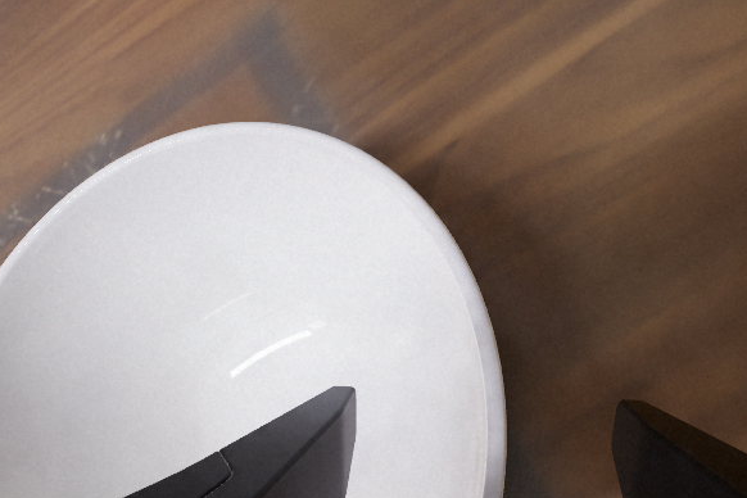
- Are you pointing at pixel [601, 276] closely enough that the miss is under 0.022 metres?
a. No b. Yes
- a
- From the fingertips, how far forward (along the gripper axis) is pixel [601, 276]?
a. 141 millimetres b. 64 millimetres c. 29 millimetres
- b
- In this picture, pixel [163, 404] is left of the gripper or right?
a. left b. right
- a
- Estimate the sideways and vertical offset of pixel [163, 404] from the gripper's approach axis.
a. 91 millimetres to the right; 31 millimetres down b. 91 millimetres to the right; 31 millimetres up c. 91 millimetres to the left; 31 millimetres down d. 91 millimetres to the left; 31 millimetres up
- c
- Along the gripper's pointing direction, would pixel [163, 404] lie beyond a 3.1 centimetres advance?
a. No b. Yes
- b
